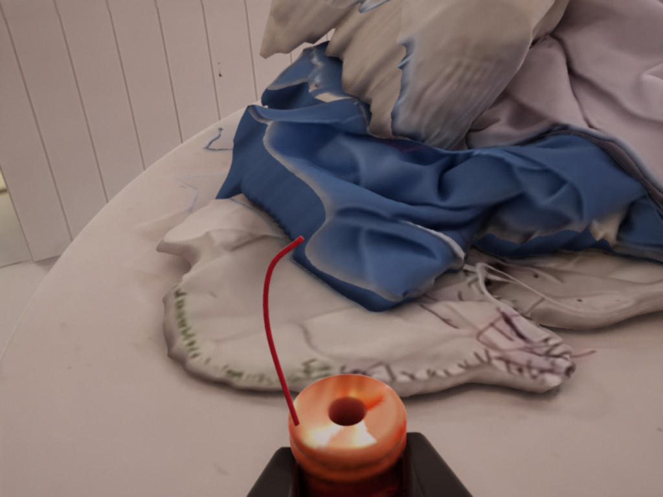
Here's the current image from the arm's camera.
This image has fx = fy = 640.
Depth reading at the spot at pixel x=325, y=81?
About 32.8 centimeters
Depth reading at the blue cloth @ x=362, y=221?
About 23.3 centimeters
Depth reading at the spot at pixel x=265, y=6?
About 156.6 centimeters
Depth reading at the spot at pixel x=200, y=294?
About 23.8 centimeters
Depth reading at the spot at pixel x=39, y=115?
About 144.9 centimeters
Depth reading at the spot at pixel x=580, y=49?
About 30.4 centimeters
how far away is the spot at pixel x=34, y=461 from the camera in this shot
About 19.4 centimeters
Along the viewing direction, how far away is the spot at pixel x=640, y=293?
About 23.0 centimeters
